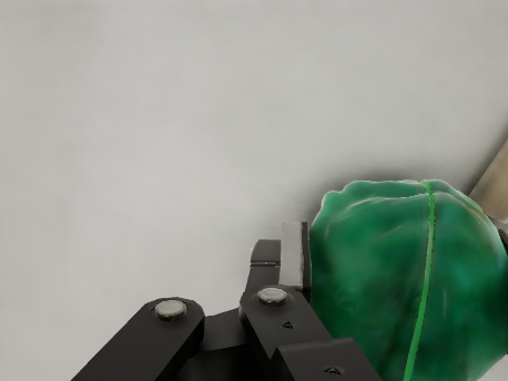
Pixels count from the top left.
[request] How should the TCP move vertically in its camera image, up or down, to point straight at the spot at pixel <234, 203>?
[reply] up
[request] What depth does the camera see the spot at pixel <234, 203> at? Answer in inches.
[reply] 7
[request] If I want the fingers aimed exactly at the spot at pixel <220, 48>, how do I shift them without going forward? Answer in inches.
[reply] left: 2 and up: 2
